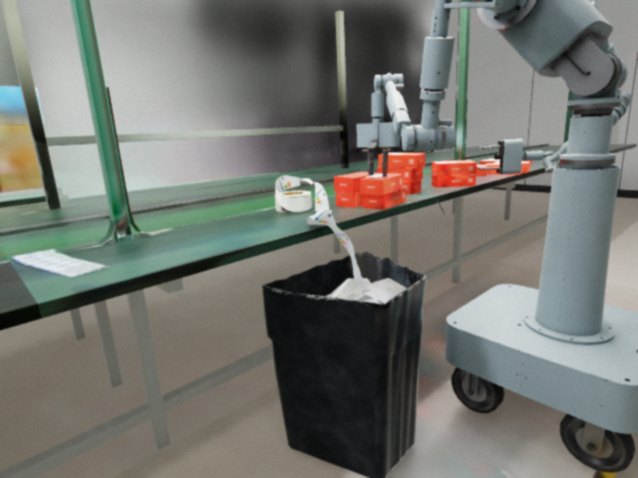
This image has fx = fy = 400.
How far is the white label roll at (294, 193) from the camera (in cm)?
149.4
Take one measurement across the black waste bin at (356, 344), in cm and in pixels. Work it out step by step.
True span ≈ 65.4 cm
Edge pixels: (331, 464), (346, 256)
Apparent span = √((346 − 331)² + (464 − 256)²) = 209 px
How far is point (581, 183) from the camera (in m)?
1.11
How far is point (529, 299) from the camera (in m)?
1.49
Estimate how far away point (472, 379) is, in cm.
136.8
